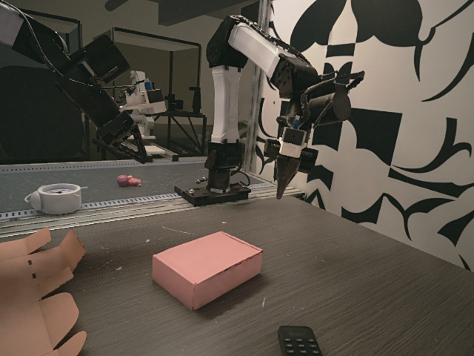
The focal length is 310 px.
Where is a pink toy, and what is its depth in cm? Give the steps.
Position in the image: (122, 181)
Edge pixels: (117, 180), (140, 181)
Apparent size = sqrt((140 - 117)**2 + (181 - 180)**2) = 23 px
Real size ~ 6.7 cm
Depth = focal length * real size / apparent size = 310 * 6.7 / 23 = 90.3 cm
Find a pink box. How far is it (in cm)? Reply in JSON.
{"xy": [184, 272], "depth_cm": 44.3}
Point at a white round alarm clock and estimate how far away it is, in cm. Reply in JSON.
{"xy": [66, 201], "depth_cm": 68.4}
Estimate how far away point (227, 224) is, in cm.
72.3
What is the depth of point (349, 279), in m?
0.538
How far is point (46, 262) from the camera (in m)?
0.497
